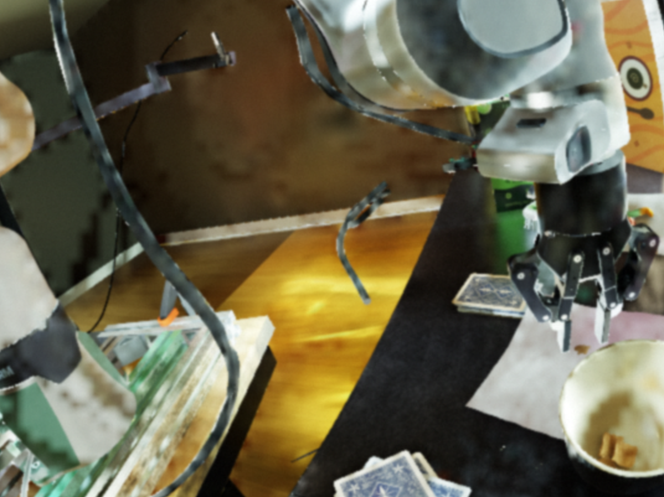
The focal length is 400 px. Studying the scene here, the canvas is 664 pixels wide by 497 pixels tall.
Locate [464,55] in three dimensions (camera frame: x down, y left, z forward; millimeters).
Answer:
(-89, -65, 169)

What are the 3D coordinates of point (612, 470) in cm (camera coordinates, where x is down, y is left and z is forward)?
(12.6, -16.0, 16.6)

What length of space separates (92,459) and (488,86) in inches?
17.30

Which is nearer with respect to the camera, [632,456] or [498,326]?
[632,456]

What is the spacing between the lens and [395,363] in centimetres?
41.2

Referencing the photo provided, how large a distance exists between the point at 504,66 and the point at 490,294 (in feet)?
1.070

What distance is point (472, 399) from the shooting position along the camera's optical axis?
32.8 cm

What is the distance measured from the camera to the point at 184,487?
339 millimetres

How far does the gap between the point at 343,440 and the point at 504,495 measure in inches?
5.99

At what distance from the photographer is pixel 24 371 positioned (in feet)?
0.885

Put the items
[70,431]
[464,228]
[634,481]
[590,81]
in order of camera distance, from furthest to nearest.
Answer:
[464,228] → [70,431] → [590,81] → [634,481]

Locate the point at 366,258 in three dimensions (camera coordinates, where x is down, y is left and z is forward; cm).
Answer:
(5.8, -20.0, 232.2)

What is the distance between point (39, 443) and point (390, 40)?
17.07 inches

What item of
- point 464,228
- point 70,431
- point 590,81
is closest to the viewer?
point 590,81

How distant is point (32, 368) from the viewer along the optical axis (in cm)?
27.5

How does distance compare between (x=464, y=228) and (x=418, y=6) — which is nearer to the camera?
(x=418, y=6)

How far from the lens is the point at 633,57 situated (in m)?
0.481

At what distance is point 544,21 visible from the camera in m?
0.168

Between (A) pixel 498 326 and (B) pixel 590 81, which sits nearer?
(B) pixel 590 81

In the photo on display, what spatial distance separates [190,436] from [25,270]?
252 mm

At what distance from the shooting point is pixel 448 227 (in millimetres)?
653

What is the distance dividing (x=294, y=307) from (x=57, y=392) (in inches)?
70.22

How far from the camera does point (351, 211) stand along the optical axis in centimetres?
36.7
